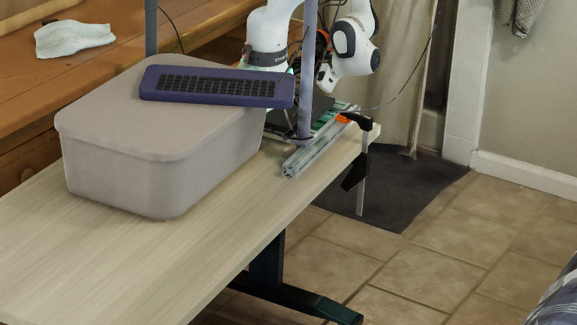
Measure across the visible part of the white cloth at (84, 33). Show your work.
Real span ≈ 21.8 cm
Endpoints: (36, 43), (110, 29)
Apparent span = sqrt((110 - 36)^2 + (43 - 29)^2) = 75 px
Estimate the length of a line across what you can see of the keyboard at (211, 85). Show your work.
Real span ≈ 37.3 cm
Endpoints: (141, 81), (294, 91)
Apparent span = sqrt((294 - 141)^2 + (91 - 81)^2) = 153 px
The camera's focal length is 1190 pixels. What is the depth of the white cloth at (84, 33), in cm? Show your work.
Distance from the camera = focal length * real span / apparent span = 1190 * 21.8 / 75 = 345.9 cm
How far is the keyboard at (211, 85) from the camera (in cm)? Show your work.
Distance from the camera = focal length * real span / apparent span = 1190 * 37.3 / 153 = 290.1 cm
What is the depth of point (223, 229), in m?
2.71
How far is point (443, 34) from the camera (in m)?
4.49
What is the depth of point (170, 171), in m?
2.65
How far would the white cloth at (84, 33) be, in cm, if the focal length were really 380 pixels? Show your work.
Distance from the camera = focal length * real span / apparent span = 380 * 21.8 / 75 = 110.5 cm
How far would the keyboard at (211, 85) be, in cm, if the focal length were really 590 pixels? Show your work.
Distance from the camera = focal length * real span / apparent span = 590 * 37.3 / 153 = 143.8 cm
